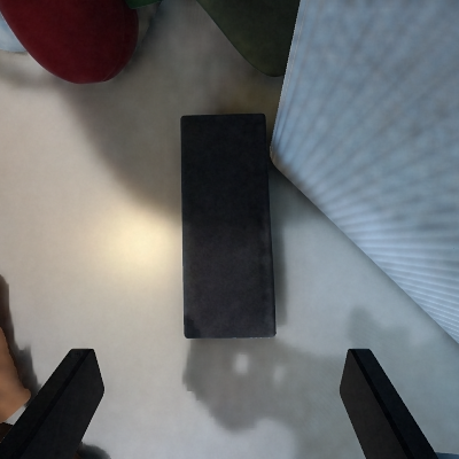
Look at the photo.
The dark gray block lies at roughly 139 millimeters from the camera.
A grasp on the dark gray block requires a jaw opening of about 48 millimeters.
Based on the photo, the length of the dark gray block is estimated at 123 millimeters.
